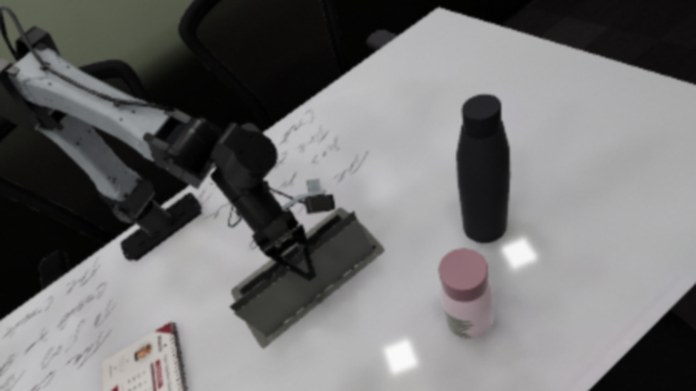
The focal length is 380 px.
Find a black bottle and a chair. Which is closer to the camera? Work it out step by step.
Black bottle: pixel (488, 188), depth ≈ 52.4 cm
Chair: pixel (285, 15), depth ≈ 120.0 cm
Compare the depths: 52.4 < 120.0
Answer: black bottle
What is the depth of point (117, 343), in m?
0.75
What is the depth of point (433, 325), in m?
0.59
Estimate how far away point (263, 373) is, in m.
0.63
